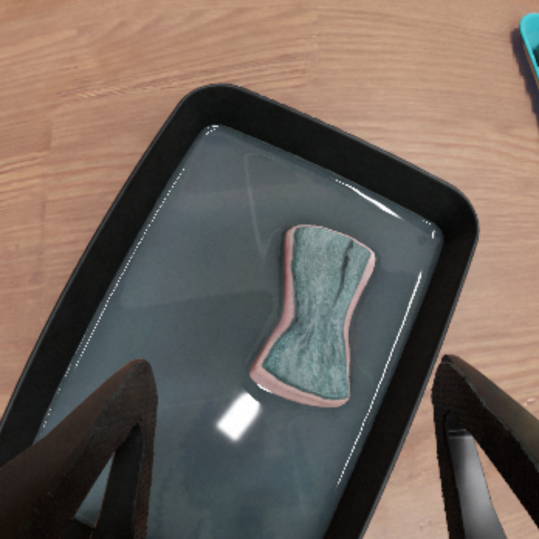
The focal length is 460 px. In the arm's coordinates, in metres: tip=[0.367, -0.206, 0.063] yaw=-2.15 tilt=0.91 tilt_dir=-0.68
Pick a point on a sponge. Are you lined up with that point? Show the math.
Sponge: pixel (295, 347)
Spot straight below the gripper: (261, 397)
Gap right in the image ~ 0.016 m
Gap up in the image ~ 0.025 m
Image right, in the arm's axes = (cos(yaw), sin(yaw)) = (cos(-2.15), sin(-2.15)) = (-0.547, -0.837)
Image up, in the arm's axes = (-sin(yaw), cos(yaw)) = (0.837, -0.547)
Move = gap right * image right + gap up * image up = 0.016 * (-0.547, -0.837) + 0.025 * (0.837, -0.547) = (0.012, -0.027) m
New position = tip + move = (0.367, -0.206) + (0.012, -0.027) = (0.379, -0.233) m
Length of the move = sqrt(0.012**2 + (-0.027)**2) = 0.030 m
Lined up (within 0.02 m)? 0.030 >= 0.02, so no
